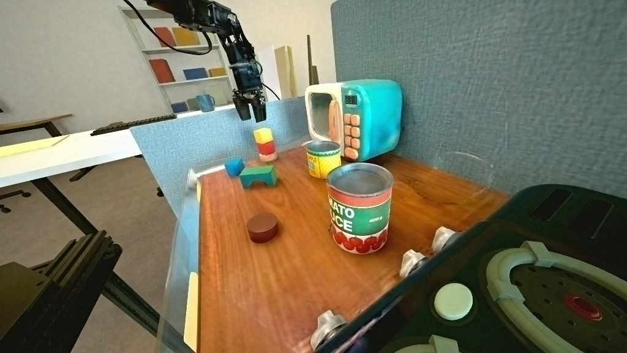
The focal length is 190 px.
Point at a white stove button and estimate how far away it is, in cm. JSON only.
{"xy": [448, 299], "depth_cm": 12.1}
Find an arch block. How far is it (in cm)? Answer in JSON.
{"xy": [249, 173], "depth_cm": 34.5}
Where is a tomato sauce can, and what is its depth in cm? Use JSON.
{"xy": [360, 190], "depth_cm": 19.0}
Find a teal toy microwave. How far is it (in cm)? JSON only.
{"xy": [369, 107], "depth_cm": 31.2}
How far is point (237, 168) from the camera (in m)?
0.398
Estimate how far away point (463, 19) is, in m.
0.245
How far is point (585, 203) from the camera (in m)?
0.177
